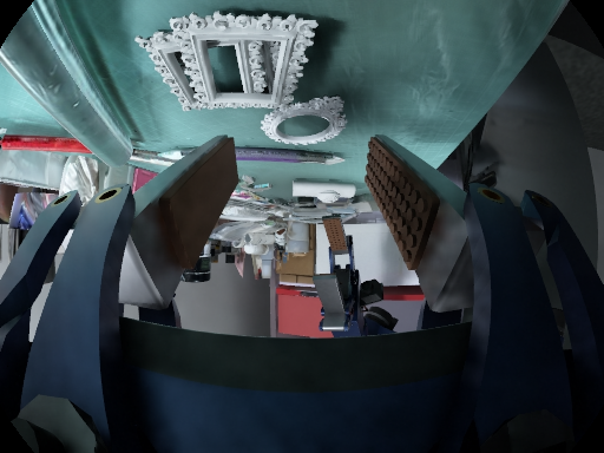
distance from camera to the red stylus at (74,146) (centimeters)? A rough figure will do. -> 9 centimeters
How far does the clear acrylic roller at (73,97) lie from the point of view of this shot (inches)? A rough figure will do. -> 2 inches
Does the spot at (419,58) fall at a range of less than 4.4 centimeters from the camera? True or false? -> False
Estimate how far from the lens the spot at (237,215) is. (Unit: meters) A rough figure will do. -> 0.32 meters
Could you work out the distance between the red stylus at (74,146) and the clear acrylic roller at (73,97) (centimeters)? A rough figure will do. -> 8 centimeters
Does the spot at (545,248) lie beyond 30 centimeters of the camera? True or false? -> True
